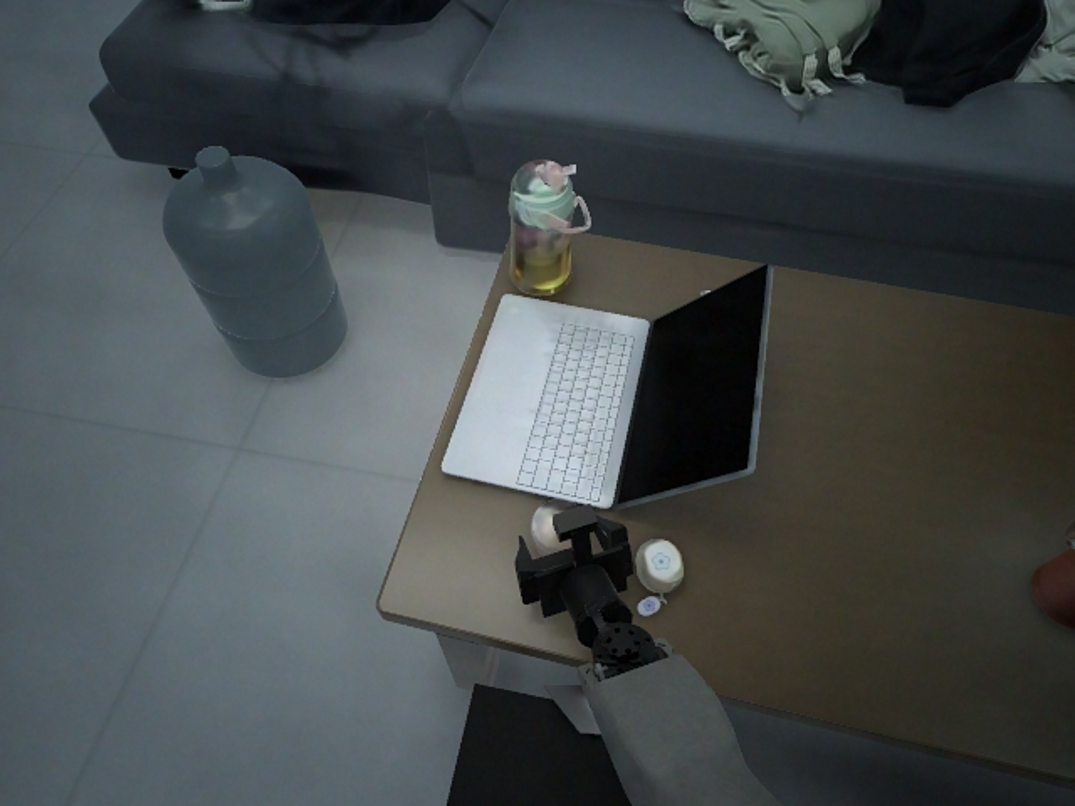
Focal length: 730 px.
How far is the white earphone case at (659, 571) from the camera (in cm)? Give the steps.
Actual size ≈ 7.4 cm
Opposite edges: (658, 539), (660, 600)
Size in pixels = √((660 − 658)² + (600 − 539)²) = 61 px
Distance = focal length × actual size ÷ size in pixels = 730 × 7.4 ÷ 61 = 88.6 cm
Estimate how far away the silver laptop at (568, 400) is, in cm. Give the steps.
Actual size ≈ 41.3 cm
Opposite edges: (458, 414), (763, 377)
Size in pixels = √((763 − 458)² + (414 − 377)²) = 307 px
Distance = focal length × actual size ÷ size in pixels = 730 × 41.3 ÷ 307 = 98.2 cm
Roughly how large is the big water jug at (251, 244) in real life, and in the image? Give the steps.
Actual size ≈ 49.5 cm
Opposite edges: (199, 152), (321, 365)
Size in pixels = √((321 − 199)² + (365 − 152)²) = 245 px
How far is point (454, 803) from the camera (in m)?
0.846
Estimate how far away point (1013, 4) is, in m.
1.418
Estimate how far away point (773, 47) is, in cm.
152.6
